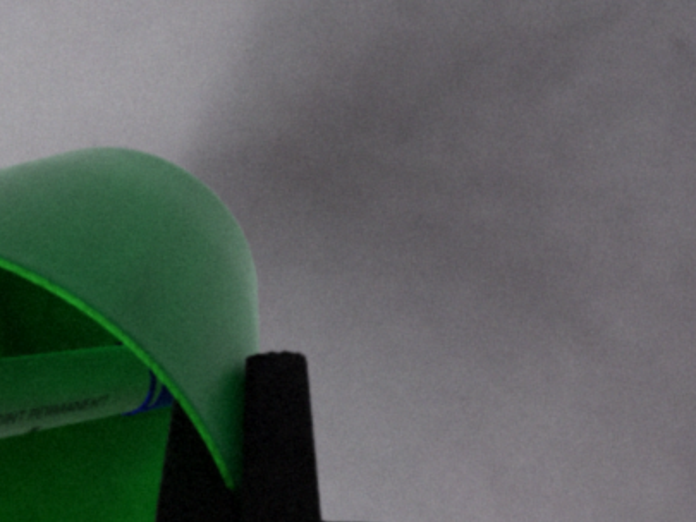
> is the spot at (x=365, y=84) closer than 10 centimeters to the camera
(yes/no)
no
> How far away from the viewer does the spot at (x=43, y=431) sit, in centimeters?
The spot at (x=43, y=431) sits about 18.1 centimeters away.
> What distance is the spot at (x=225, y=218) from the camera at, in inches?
About 6.6 inches from the camera.
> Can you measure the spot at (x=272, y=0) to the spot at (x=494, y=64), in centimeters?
About 5.0 centimeters apart.
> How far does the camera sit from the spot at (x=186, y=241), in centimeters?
Its depth is about 13.8 centimeters.
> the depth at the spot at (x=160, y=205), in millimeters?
Depth: 143 millimeters.
